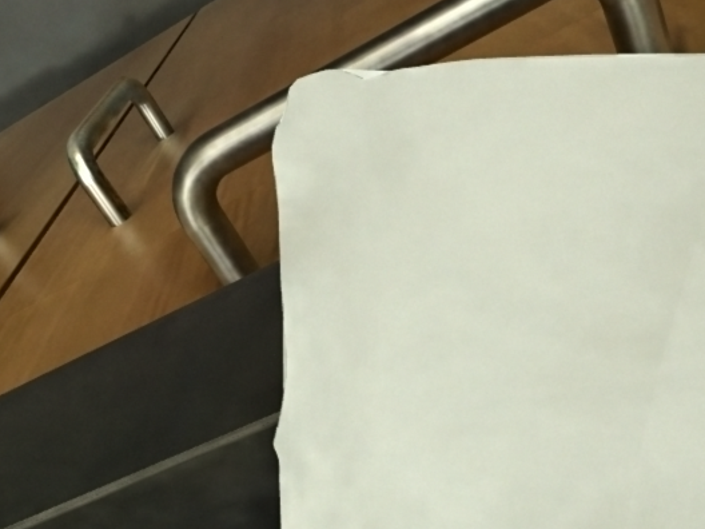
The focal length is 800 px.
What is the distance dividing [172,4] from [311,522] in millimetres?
881

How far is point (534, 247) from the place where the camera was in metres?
0.068

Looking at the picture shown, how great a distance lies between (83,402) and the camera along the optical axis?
0.358 ft

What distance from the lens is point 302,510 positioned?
7.7cm

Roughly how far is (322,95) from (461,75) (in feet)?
0.034

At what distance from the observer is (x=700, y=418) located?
0.079 m

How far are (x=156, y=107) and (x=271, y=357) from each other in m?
0.313

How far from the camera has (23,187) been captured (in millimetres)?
482

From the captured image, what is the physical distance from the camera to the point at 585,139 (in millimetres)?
64

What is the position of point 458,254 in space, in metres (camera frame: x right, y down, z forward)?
(0.009, -0.001, 0.067)

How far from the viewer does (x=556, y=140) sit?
6.4 centimetres

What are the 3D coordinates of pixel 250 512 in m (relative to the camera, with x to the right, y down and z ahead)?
(-0.012, 0.028, 0.088)

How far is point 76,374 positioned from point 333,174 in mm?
73

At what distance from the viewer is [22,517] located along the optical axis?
0.299 ft

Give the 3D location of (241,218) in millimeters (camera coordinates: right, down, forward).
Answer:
(-31, -12, 225)

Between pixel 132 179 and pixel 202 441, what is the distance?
0.283 m

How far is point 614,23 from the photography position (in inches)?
6.24

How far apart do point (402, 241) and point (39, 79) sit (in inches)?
37.14
